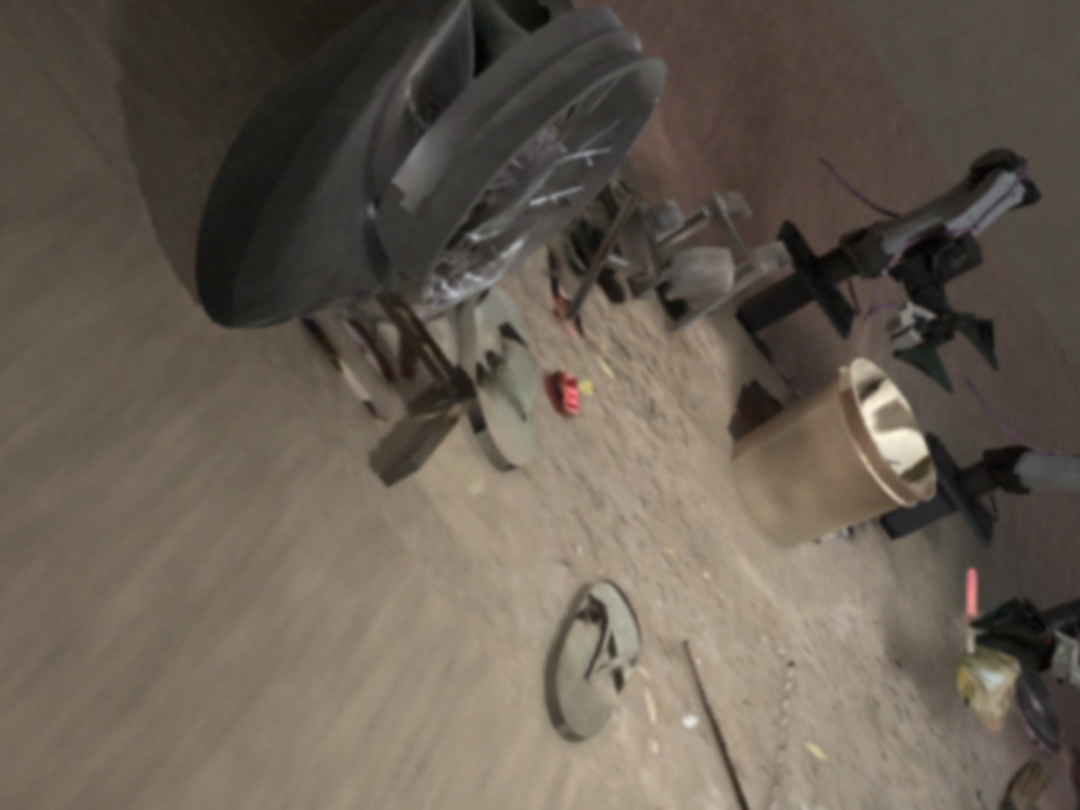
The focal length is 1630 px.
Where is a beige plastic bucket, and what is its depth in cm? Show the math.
Location: (829, 437)
Opposite edges: (799, 400), (859, 520)
Size in pixels = sqrt((859 - 799)^2 + (520 - 400)^2) = 134 px
Actual size ≈ 21.8 cm
Depth = focal length * actual size / size in pixels = 1630 * 21.8 / 134 = 265.2 cm
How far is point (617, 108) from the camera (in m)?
2.169
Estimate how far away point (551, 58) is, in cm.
185.6
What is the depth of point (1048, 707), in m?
3.433
